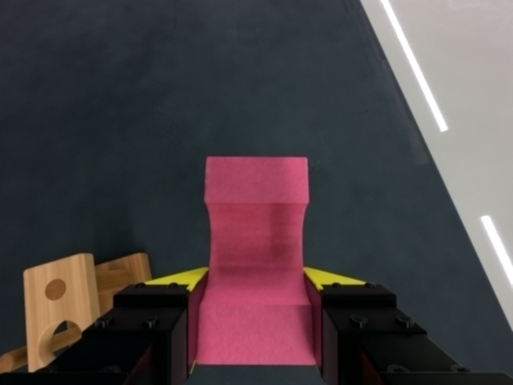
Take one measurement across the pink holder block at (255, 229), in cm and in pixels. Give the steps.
True size ≈ 7.7 cm
Endpoints: (255, 364), (256, 157)
Size in pixels = √((256 - 255)² + (364 - 157)²) = 207 px
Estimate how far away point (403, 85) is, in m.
1.171
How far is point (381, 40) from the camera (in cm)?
124.1
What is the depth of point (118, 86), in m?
0.272
